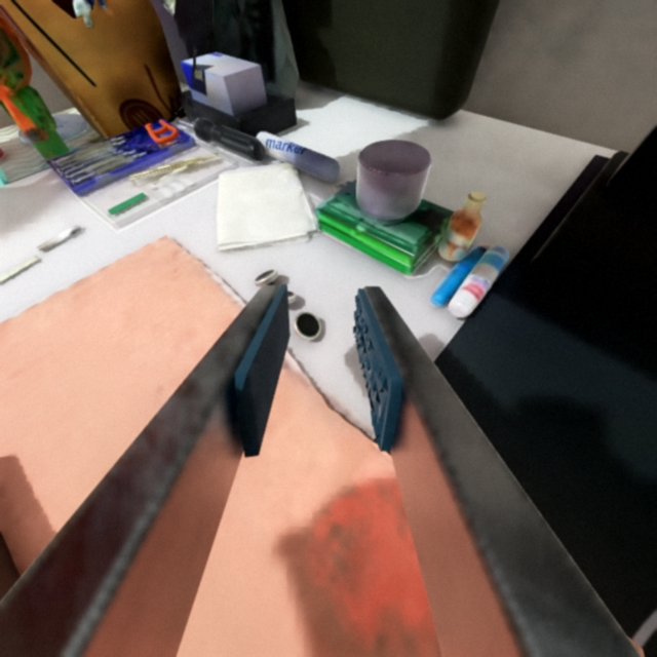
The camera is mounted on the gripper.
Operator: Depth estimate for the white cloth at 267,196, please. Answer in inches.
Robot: ~8.7 in.
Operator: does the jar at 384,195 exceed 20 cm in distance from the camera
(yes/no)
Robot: No.
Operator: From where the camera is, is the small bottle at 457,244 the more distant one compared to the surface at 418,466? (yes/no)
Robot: Yes.
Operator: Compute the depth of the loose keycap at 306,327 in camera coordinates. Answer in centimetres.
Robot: ~14.4 cm.
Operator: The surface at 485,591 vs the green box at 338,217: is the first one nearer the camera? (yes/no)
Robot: Yes.
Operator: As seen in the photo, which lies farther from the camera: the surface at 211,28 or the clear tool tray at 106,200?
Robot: The surface at 211,28.
